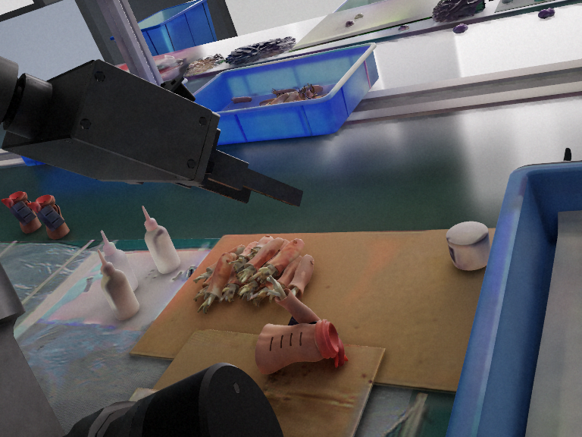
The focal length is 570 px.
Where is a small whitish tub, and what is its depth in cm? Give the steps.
Position in the image: (467, 237)
Opposite edges: (464, 222), (474, 270)
Size in the image = √((474 − 464)² + (270 − 222)²) = 49 px
Physical size ≈ 5.2 cm
Distance from the camera = focal length × physical size ÷ size in the image = 570 × 5.2 ÷ 49 = 60.5 cm
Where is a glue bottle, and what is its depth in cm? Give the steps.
Position in the image: (118, 304)
Opposite edges: (107, 301), (131, 289)
Size in the image = √((131 − 107)² + (301 − 289)²) = 27 px
Physical size ≈ 3.3 cm
Distance from the camera = focal length × physical size ÷ size in the image = 570 × 3.3 ÷ 27 = 69.7 cm
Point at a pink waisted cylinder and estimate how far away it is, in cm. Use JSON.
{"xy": [303, 344], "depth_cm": 52.6}
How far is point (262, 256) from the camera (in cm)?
69.4
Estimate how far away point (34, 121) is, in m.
0.33
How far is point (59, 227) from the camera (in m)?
1.08
